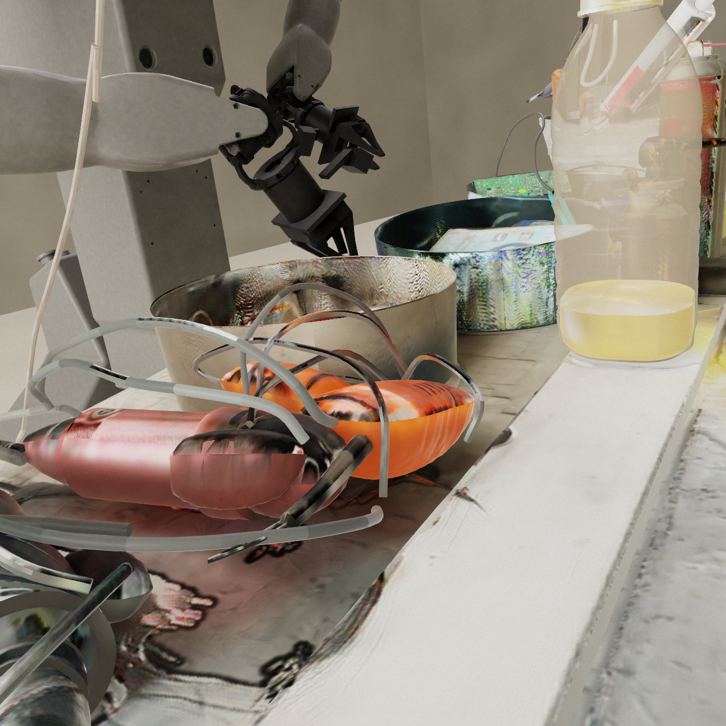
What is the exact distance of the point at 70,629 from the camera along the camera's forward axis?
10.20 inches

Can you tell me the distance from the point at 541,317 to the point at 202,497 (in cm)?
48.4

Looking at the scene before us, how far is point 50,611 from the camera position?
0.955 feet

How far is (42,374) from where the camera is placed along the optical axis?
1.579 feet

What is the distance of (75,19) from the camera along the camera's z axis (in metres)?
0.947

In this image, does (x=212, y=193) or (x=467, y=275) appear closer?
(x=467, y=275)

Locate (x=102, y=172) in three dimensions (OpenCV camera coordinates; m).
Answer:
(-0.377, -0.275, 1.026)

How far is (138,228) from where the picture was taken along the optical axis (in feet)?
3.399

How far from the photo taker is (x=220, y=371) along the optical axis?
57.8cm

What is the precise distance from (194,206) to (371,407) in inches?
32.01

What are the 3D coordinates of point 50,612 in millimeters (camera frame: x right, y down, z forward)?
(-128, 102, 291)

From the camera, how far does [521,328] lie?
760 mm

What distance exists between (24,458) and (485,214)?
68.9 cm

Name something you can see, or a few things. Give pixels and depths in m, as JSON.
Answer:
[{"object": "thin beige strip", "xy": [93, 64], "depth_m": 0.330}]

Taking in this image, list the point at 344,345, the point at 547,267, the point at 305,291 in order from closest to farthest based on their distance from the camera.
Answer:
the point at 344,345 → the point at 547,267 → the point at 305,291

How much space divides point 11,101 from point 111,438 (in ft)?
1.303

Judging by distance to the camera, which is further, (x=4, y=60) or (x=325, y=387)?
(x=4, y=60)

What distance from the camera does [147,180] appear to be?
1046mm
